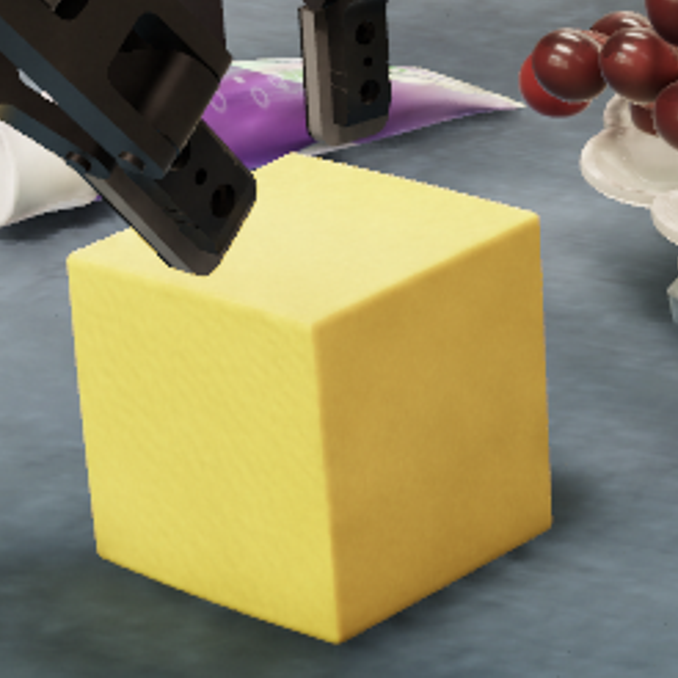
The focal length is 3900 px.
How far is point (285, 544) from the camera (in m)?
0.78
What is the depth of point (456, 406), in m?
0.79
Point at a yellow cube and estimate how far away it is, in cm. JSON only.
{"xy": [414, 315], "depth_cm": 77.5}
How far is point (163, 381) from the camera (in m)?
0.79
